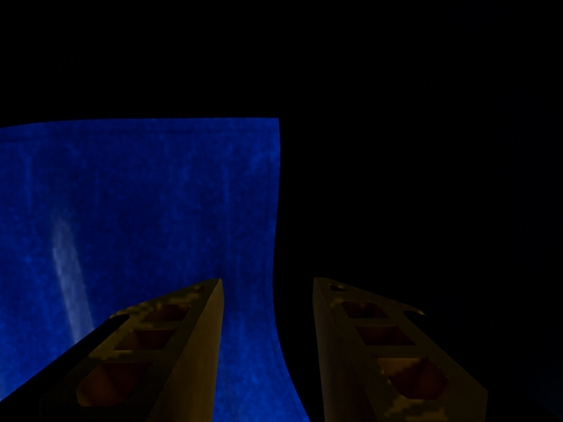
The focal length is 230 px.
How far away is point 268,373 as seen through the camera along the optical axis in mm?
105

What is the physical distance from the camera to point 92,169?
0.09m

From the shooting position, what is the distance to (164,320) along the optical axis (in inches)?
2.72

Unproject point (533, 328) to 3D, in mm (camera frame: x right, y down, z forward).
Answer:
(117, 55, 113)

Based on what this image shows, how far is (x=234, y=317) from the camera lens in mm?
99

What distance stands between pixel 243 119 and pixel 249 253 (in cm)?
5.6

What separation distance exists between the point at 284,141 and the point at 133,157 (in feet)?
0.20

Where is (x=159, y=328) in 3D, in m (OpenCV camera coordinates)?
(-0.031, 0.030, 0.055)

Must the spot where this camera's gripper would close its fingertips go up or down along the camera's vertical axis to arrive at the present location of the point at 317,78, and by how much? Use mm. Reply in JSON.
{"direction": "up", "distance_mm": 84}

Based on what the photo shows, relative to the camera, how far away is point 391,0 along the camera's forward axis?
3.56 inches

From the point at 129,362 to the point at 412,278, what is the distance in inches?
4.29

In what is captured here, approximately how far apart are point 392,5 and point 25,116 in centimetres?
15.3

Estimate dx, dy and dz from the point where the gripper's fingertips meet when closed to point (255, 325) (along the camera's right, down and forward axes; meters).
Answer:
(-0.006, 0.021, 0.008)

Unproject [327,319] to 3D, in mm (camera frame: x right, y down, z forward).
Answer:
(13, 32, 67)

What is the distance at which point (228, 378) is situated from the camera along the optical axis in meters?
0.10

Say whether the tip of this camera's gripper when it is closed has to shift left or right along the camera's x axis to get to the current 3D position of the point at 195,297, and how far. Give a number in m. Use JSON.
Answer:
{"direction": "left", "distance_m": 0.022}

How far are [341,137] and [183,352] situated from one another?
9.0cm

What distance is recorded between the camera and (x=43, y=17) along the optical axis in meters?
0.08

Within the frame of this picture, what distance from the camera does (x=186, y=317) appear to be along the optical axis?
0.197ft

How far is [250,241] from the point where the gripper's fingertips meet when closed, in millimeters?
19

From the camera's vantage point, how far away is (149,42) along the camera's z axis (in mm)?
86

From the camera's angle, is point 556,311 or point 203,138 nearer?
point 203,138

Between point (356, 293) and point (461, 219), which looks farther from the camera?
point (461, 219)

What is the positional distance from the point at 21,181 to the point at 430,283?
18.0 centimetres
